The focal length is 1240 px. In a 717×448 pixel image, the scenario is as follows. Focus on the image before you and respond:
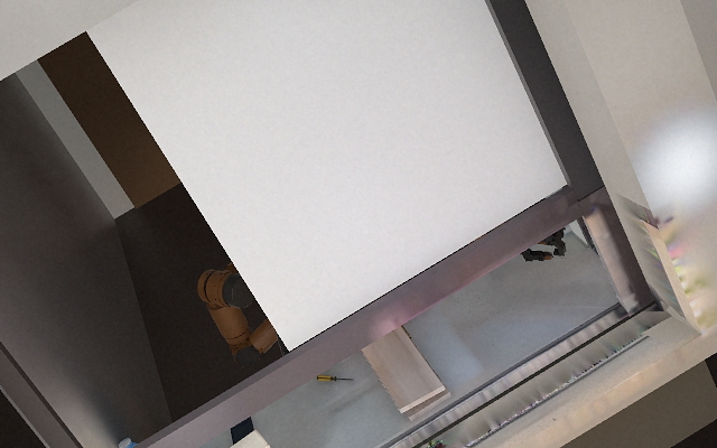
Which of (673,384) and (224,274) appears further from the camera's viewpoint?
(224,274)

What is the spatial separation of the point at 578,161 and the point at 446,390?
35.51 inches

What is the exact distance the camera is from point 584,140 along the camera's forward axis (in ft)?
12.31

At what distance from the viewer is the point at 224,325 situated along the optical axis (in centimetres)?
460.6

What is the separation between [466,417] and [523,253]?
63.7 cm

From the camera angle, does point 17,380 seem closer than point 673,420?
Yes

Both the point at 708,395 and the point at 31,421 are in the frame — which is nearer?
the point at 31,421

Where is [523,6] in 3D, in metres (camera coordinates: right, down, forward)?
(0.469, -0.618, 3.528)

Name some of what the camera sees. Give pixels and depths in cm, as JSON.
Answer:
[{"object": "light wooden board", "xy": [394, 371], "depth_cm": 427.7}]

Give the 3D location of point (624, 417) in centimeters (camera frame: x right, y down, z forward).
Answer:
(89.2, 64.8, 417.1)

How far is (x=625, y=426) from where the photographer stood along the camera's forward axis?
418.7 cm

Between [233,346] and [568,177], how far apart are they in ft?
5.09

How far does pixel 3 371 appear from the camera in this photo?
3506 millimetres

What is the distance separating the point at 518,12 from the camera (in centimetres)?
353.1

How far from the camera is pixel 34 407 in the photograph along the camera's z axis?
3.57 m

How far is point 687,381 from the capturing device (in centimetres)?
418.8

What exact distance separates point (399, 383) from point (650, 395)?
841mm

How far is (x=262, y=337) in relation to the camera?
4618 millimetres
